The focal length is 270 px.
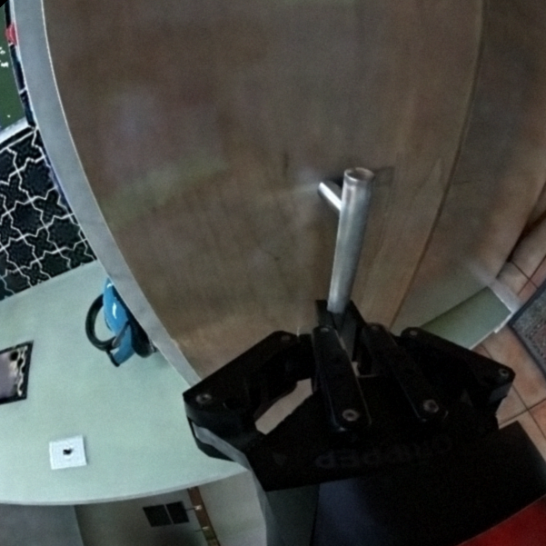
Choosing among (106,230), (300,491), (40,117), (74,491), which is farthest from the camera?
(74,491)

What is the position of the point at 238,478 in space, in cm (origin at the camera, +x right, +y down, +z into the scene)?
(-23.3, 126.0, 135.2)

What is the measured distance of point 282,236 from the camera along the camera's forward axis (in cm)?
13.2

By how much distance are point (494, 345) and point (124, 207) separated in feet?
3.635

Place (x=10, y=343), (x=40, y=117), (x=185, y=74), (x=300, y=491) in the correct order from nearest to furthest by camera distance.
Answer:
(x=300, y=491) → (x=185, y=74) → (x=40, y=117) → (x=10, y=343)

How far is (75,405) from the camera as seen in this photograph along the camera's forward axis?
1.618ft

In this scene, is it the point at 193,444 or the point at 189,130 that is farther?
the point at 193,444

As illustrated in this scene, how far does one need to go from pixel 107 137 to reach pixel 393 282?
0.207 metres

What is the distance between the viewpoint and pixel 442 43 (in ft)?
0.256

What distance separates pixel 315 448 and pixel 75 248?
1.026 m

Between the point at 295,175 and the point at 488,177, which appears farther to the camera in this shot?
the point at 488,177

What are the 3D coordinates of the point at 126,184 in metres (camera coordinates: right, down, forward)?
(-0.054, -0.032, 0.088)

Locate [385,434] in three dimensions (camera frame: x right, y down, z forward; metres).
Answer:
(0.032, 0.046, 0.064)

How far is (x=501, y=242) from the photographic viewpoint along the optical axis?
0.499 m

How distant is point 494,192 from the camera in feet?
1.134

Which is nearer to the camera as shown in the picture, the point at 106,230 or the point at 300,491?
the point at 300,491

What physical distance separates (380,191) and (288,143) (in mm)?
61

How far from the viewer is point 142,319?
249 mm

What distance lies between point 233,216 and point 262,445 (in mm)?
88

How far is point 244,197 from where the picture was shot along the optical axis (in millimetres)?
110

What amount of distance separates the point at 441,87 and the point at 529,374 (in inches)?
39.96

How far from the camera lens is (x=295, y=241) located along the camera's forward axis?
0.137 meters

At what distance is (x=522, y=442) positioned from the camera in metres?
0.029
